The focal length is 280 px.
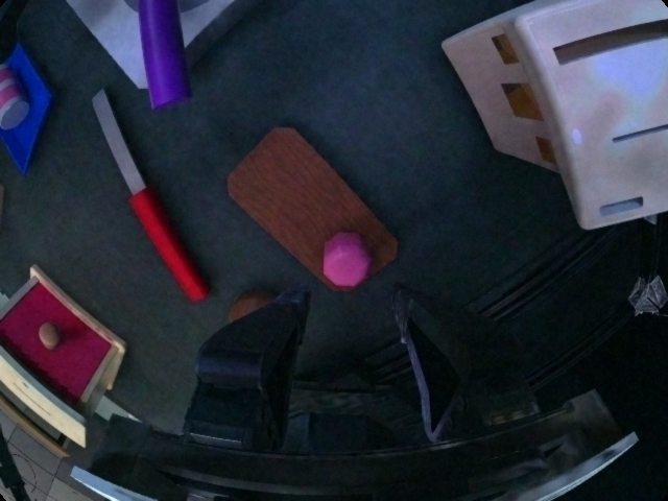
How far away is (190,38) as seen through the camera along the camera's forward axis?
0.10 meters

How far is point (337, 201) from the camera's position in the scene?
6.46 inches

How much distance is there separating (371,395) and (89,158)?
29.4 cm

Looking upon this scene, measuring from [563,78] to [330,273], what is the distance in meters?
0.14

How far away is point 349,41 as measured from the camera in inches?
4.95

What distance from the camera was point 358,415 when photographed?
0.765 feet

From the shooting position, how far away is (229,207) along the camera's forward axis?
0.565ft

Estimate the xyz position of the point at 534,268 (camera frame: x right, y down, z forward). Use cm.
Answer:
(17.2, 1.6, 20.1)

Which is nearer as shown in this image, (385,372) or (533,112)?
(533,112)

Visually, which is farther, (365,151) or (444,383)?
(365,151)

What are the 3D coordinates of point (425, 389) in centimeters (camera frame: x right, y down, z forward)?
(3.6, 5.6, 10.0)

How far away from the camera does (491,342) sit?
7.0 centimetres

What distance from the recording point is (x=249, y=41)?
4.87 inches

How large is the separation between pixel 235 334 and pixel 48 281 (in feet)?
0.99

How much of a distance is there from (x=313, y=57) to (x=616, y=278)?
1.225ft

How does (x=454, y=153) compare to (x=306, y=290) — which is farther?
(x=454, y=153)

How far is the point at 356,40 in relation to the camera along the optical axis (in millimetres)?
125
